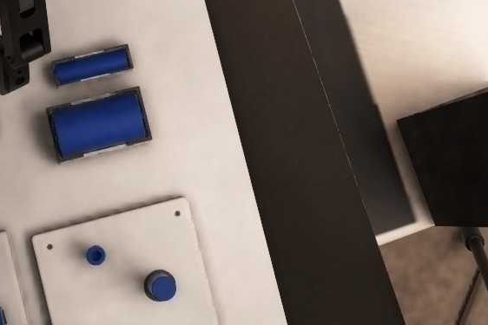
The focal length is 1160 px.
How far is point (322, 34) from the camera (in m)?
1.454
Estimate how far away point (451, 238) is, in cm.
175.3
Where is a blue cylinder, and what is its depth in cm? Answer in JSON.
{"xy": [157, 282], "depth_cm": 76.6}
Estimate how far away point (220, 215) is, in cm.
82.6
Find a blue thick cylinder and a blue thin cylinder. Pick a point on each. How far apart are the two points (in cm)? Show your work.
Blue thick cylinder: pixel (113, 124), depth ≈ 78.9 cm
Blue thin cylinder: pixel (91, 67), depth ≈ 81.0 cm
Offset in the image plane ≈ 4.3 cm
Depth offset = 81.0 − 78.9 = 2.1 cm
Total distance = √(offset in the image plane² + depth offset²) = √(4.3² + 2.1²) = 4.8 cm
